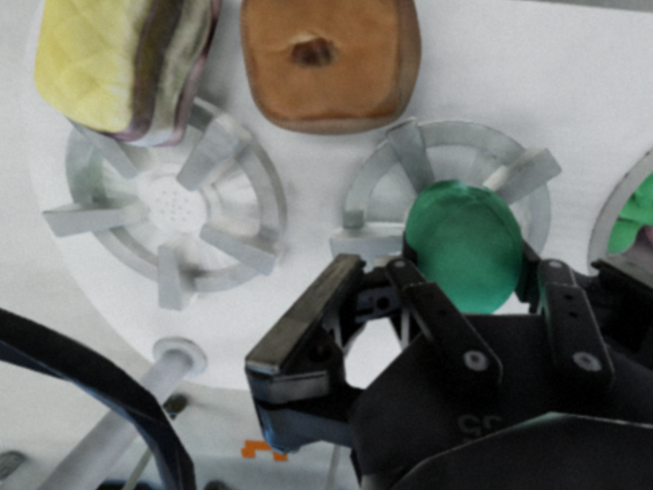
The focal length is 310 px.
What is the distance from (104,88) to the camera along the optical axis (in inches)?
5.70

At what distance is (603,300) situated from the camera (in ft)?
0.303

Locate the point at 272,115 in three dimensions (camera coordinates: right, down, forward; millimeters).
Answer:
(-19, -57, 143)

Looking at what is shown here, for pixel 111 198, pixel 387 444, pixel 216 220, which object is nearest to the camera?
pixel 387 444

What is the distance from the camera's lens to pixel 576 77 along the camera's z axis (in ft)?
0.446

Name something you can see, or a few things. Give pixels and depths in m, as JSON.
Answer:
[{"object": "light grey chair", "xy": [2, 470], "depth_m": 1.336}, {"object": "brown plush toy", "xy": [352, 67], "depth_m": 0.116}]

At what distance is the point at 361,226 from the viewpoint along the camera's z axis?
0.194 m

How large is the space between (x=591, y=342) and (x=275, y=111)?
0.141 m

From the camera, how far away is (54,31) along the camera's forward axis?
0.144 m

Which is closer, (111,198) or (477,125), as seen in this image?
(477,125)

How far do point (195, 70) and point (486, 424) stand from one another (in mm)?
184

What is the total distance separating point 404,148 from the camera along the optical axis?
0.502 ft

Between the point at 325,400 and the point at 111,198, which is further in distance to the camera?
the point at 111,198

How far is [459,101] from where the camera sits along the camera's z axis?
15.8 centimetres

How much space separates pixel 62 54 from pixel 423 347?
0.171m

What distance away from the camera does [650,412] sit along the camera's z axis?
0.051 metres

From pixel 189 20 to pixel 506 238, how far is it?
0.168 m

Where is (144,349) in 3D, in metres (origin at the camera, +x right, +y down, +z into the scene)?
(-0.141, 0.088, 0.305)
